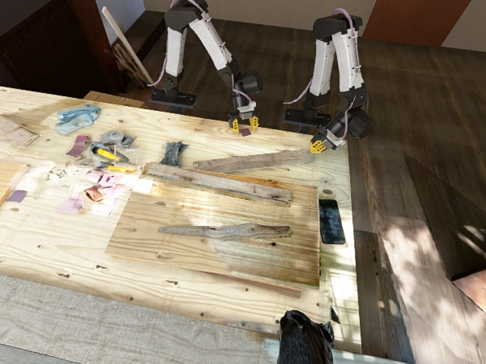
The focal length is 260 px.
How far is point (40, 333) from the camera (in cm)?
63.6
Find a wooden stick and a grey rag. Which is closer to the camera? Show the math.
Wooden stick: at (269, 230), depth ≈ 76.8 cm
Grey rag: at (115, 137), depth ≈ 103.5 cm
Compare the depths: 76.8 < 103.5
Answer: wooden stick
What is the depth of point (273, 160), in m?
1.009
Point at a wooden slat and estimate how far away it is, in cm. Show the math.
Position in the image: (183, 175)
Opposite edges: (150, 168), (291, 197)
Apparent size = √((291 − 150)² + (197 − 168)²) = 144 px
Actual size ≈ 47.4 cm
Depth = focal length × actual size / apparent size = 260 × 47.4 / 144 = 85.6 cm
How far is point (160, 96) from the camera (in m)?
1.204
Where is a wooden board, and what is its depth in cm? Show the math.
Position in the image: (286, 255)
Opposite edges: (124, 206), (319, 238)
Apparent size = √((319 − 124)² + (238 − 206)²) = 198 px
Actual size ≈ 59.8 cm
Depth = focal length × actual size / apparent size = 260 × 59.8 / 198 = 78.5 cm
